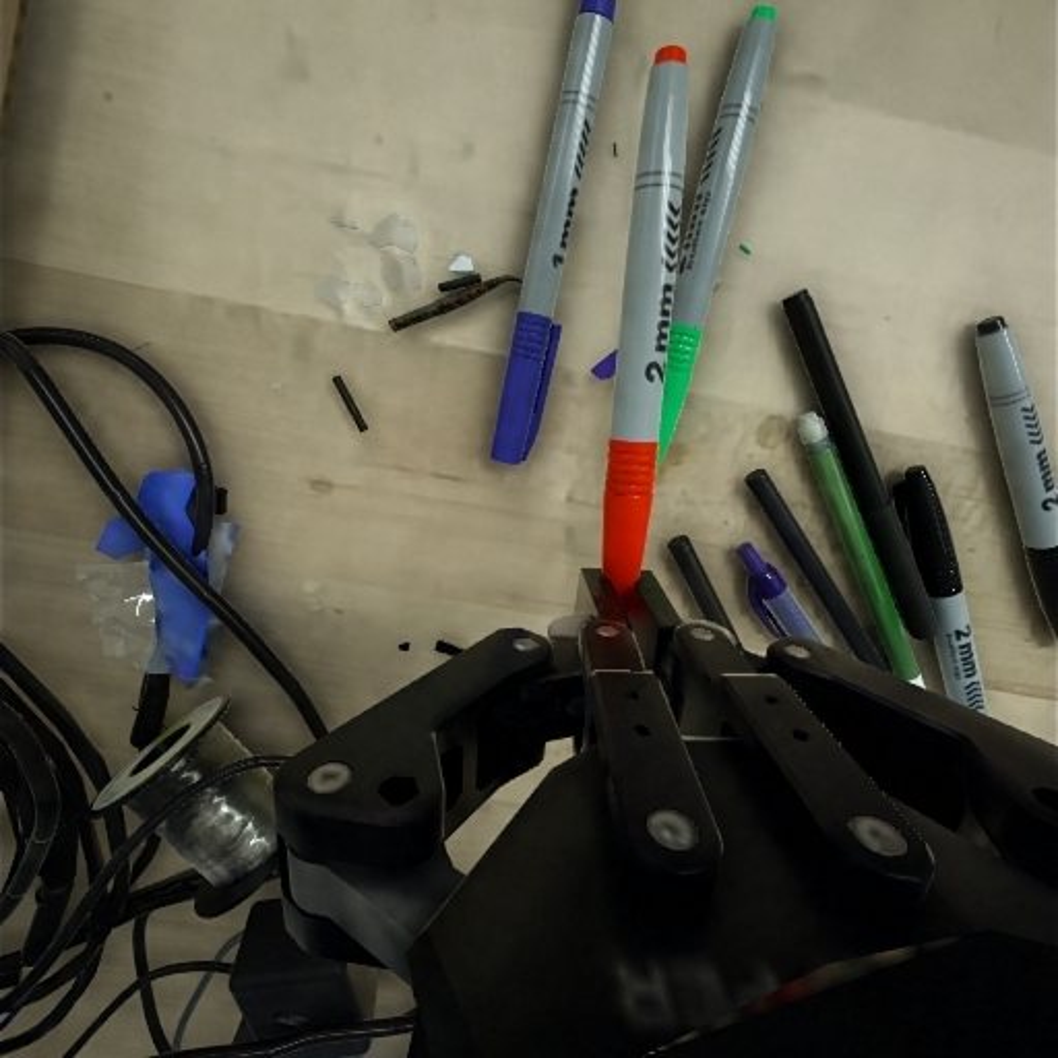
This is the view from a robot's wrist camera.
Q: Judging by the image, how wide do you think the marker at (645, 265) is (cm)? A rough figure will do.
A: 1 cm
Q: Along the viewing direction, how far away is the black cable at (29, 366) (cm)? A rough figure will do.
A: Close to 17 cm.
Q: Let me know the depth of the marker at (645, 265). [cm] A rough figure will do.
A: It's roughly 13 cm from the lens.
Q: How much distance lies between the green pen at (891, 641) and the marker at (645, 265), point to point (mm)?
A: 177 mm
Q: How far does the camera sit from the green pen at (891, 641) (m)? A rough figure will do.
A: Its depth is about 0.22 m.
